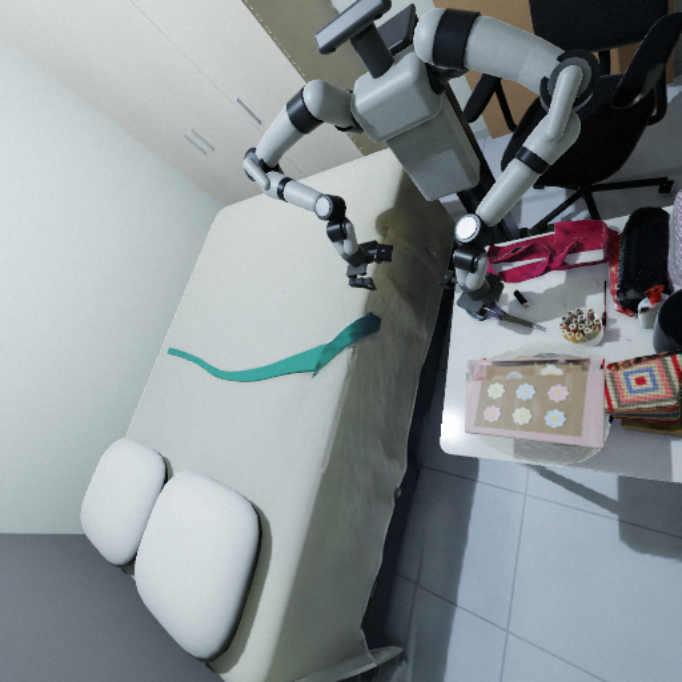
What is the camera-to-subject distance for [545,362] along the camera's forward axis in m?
0.770

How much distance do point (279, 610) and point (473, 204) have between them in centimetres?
142.4

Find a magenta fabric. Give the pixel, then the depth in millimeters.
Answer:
(581, 231), 951 millimeters

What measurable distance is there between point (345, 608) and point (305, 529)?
0.410 meters

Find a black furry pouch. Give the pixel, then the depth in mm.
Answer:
[652,257], 751 mm

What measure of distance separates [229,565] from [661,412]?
1096 millimetres

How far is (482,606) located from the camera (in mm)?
1415

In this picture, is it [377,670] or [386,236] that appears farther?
[377,670]

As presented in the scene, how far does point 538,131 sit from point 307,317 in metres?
0.938

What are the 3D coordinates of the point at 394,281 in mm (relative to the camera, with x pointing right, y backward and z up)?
(203, -1434, 223)

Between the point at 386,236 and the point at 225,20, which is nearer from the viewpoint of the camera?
the point at 386,236

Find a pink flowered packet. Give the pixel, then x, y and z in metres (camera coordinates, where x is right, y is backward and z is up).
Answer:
(526, 413), at (0.369, -0.756, -0.144)

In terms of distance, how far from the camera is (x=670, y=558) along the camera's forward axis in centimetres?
116.7

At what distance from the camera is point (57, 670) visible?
38.93 inches

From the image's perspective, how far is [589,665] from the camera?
118.9 centimetres

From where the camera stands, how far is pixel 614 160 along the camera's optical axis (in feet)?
4.116

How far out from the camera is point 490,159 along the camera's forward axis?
2181 mm

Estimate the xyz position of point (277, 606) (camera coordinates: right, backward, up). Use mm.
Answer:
(-178, -1069, -747)

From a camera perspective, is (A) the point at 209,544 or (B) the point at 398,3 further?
(B) the point at 398,3

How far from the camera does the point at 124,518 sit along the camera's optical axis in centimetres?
148.7

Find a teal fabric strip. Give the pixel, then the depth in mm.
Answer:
[312,356], 1332 mm
